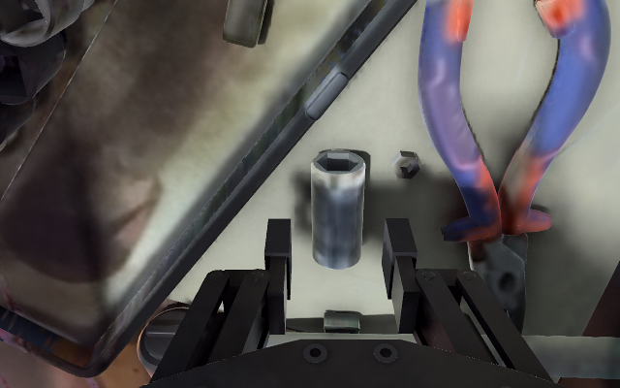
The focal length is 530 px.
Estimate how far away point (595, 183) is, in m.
0.219
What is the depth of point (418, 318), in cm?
14.3
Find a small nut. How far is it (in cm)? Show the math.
Location: (415, 165)
Opposite edges: (399, 151), (411, 179)
Apparent size = sqrt((411 - 399)^2 + (179 - 151)^2) = 30 px
Actual size: about 1.2 cm
Distance = focal length * actual size / apparent size = 530 * 1.2 / 30 = 21.2 cm
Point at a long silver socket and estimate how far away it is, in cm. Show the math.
Location: (339, 247)
Opposite edges: (338, 150), (338, 269)
Apparent size = 269 - 150 = 119 px
Actual size: about 4.8 cm
Distance = focal length * actual size / apparent size = 530 * 4.8 / 119 = 21.4 cm
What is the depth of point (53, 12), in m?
0.141
